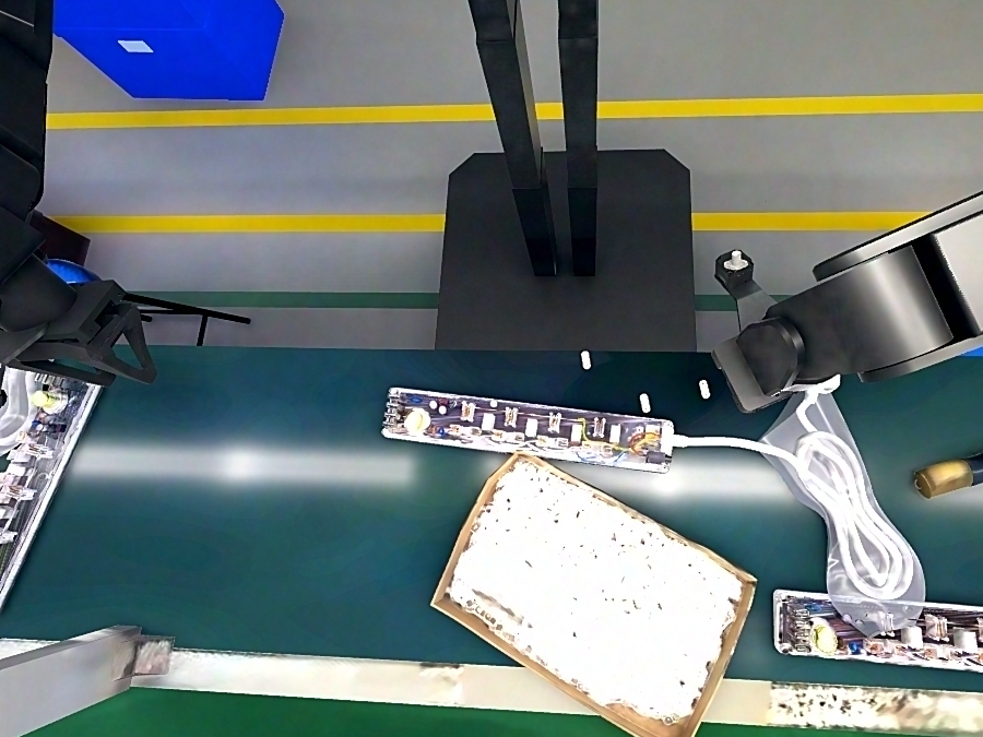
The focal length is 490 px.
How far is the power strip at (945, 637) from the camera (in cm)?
48.2
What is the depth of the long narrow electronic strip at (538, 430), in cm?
56.1
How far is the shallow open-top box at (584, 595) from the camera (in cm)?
51.0
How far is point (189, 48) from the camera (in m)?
1.432
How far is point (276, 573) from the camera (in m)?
0.567
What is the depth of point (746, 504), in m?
0.550
